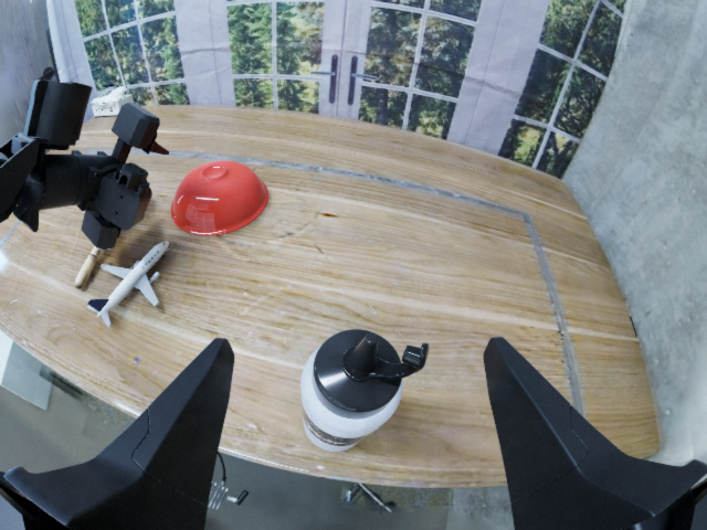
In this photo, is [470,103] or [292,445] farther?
[470,103]

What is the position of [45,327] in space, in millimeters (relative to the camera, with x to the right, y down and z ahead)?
(-423, 86, 264)

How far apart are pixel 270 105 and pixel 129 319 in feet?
2.090

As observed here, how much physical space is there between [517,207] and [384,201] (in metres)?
0.297

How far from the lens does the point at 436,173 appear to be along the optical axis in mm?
596

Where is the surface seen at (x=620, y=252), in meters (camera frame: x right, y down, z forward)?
(0.574, -0.027, 0.485)

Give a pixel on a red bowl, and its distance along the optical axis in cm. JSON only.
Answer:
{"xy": [234, 198], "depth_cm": 40.7}

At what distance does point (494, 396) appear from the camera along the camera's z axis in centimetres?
8.5

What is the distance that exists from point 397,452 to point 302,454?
3.66 inches

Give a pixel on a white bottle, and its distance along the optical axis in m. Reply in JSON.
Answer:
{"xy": [334, 426], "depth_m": 0.152}

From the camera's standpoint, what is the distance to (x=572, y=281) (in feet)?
1.496

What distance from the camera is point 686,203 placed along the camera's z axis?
30.6 cm

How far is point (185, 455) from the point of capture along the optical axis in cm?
6.1

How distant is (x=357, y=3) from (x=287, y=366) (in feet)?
2.302

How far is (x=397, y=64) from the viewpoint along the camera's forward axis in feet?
1.964

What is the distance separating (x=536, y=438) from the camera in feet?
0.201

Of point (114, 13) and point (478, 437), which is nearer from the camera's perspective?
point (478, 437)

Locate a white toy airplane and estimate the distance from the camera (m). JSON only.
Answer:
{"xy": [137, 278], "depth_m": 0.326}

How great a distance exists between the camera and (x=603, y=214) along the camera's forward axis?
554mm

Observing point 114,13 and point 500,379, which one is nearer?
point 500,379
